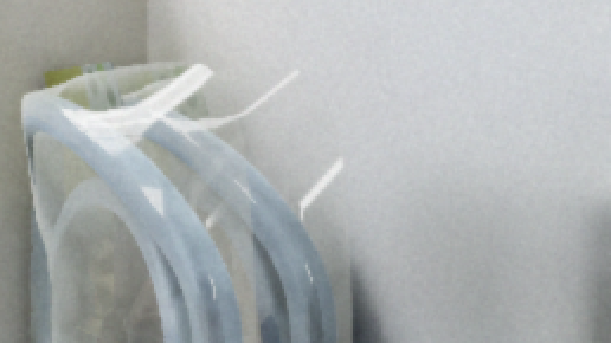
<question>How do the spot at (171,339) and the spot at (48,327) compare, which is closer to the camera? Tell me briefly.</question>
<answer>Should be the spot at (171,339).</answer>
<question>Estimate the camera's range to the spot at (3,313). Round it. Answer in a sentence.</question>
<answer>The spot at (3,313) sits about 0.34 meters away.</answer>
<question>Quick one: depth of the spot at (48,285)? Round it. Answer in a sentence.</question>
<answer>It's about 0.32 meters away.</answer>
